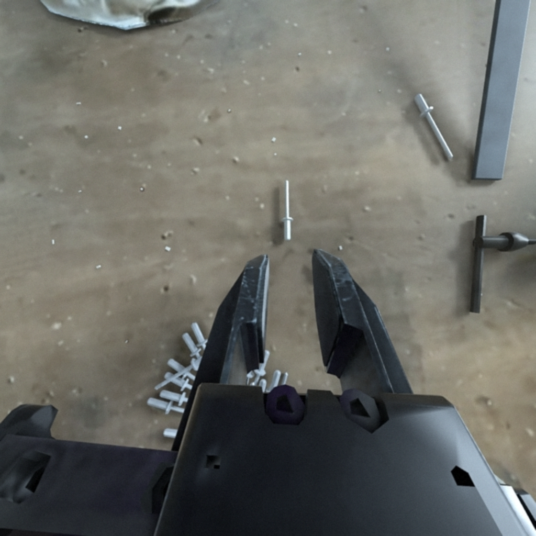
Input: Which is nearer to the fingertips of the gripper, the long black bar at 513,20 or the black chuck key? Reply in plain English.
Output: Between the long black bar at 513,20 and the black chuck key, the end effector is closest to the black chuck key.
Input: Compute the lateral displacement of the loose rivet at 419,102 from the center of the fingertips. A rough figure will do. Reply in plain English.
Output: Measured sideways from the fingers, the position of the loose rivet at 419,102 is 9 cm right.
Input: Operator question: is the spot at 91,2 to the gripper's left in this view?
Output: Yes.
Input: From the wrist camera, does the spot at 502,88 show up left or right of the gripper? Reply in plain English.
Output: From the hand's current position, the spot at 502,88 is to the right.
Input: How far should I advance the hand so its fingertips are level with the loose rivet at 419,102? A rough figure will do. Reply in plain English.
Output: The axial distance from the jaws to the loose rivet at 419,102 is 9 cm.
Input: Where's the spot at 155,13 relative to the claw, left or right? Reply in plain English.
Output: Horizontally, the spot at 155,13 is offset from the gripper to the left.
